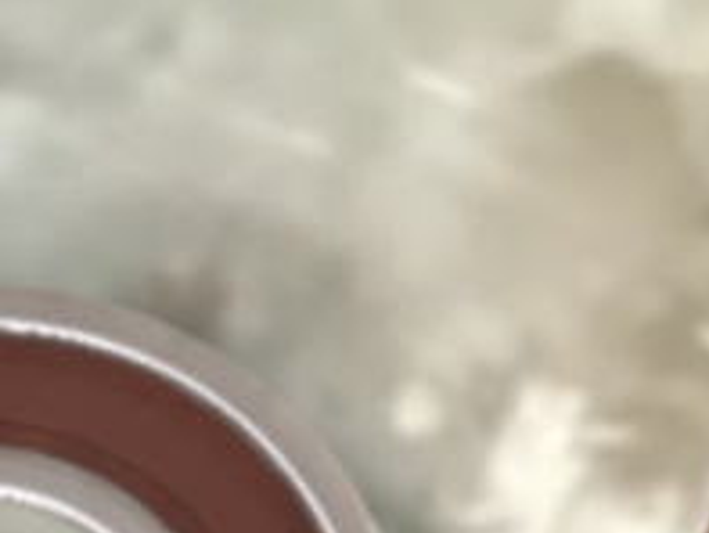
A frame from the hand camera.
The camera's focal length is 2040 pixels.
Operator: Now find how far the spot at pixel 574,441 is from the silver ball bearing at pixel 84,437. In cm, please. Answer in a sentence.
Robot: A straight line from the silver ball bearing at pixel 84,437 to the spot at pixel 574,441 would be 6.3 cm long.
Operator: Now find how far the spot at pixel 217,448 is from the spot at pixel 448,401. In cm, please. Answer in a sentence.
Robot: A straight line from the spot at pixel 448,401 to the spot at pixel 217,448 would be 3.9 cm long.
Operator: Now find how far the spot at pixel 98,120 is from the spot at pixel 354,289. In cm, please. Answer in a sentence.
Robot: A straight line from the spot at pixel 354,289 to the spot at pixel 98,120 would be 4.1 cm long.
